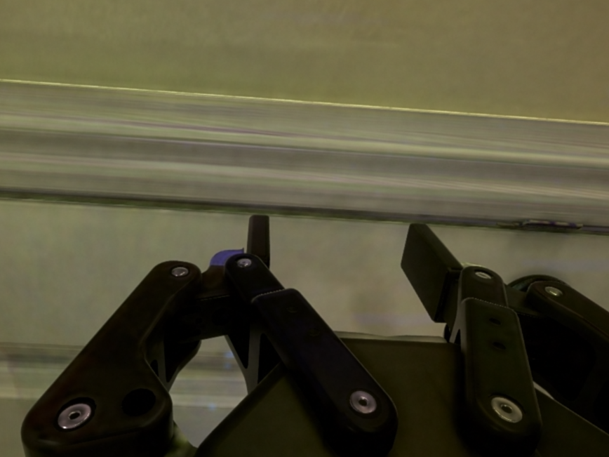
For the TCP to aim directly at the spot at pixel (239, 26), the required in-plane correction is 5 cm left and 9 cm up.
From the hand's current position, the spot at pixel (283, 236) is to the left.
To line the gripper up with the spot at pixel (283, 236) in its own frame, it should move 2 cm left and 4 cm down.
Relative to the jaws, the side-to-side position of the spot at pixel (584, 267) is 19 cm right.
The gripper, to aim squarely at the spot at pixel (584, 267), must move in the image down.
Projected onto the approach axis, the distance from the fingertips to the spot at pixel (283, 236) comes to 8 cm.
